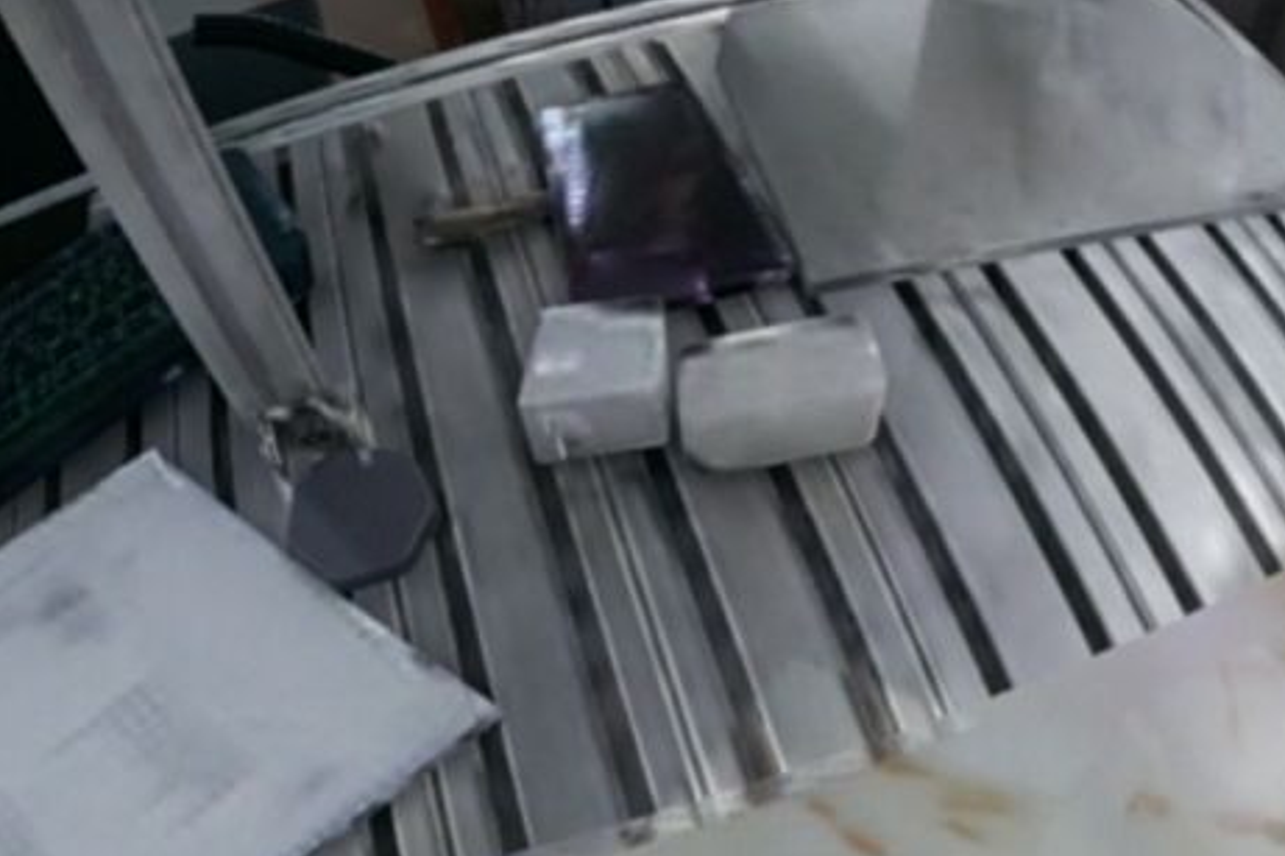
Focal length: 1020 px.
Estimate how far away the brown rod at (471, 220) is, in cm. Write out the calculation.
Actual size ≈ 5.9 cm
Endpoints: (415, 234), (551, 202)
Apparent size = sqrt((551 - 415)^2 + (234 - 202)^2) = 140 px
Distance from the camera = focal length * actual size / apparent size = 1020 * 5.9 / 140 = 43.0 cm
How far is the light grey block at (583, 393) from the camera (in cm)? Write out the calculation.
Actual size ≈ 4.9 cm
Endpoints: (519, 402), (668, 383)
Apparent size = sqrt((668 - 519)^2 + (402 - 383)^2) = 150 px
Distance from the camera = focal length * actual size / apparent size = 1020 * 4.9 / 150 = 33.3 cm
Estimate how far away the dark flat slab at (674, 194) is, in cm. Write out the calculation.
Actual size ≈ 8.4 cm
Endpoints: (554, 221), (746, 179)
Apparent size = sqrt((746 - 554)^2 + (221 - 179)^2) = 197 px
Distance from the camera = focal length * actual size / apparent size = 1020 * 8.4 / 197 = 43.5 cm
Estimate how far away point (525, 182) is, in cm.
44.4
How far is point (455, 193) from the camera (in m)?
0.465
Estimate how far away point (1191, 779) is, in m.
0.263
